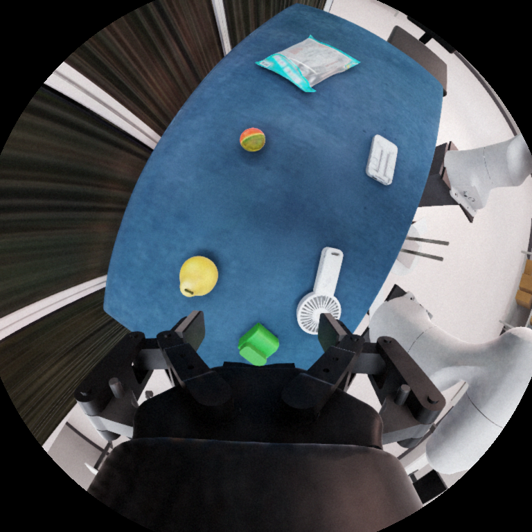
The gripper is lined up with the green block near x=255, y=353 once it moves 0.7 inches to the left and 6.6 inches down.
Comparing the yellow pear near x=195, y=269 with the white rectangular slab near x=386, y=151, the fingertips are nearer to the yellow pear.
Projected onto the approach axis, the distance from the fingertips to the white handheld fan near x=317, y=304 comes to 9.4 inches.
My fingers reach the spot at x=237, y=194 once I move 2.0 inches to the left, 5.6 inches up and 9.6 inches forward.
The approach-axis offset between the TCP and the green block near x=255, y=353 is 8.0 inches.
In the photo, the white handheld fan near x=317, y=304 is found to the right of the gripper.
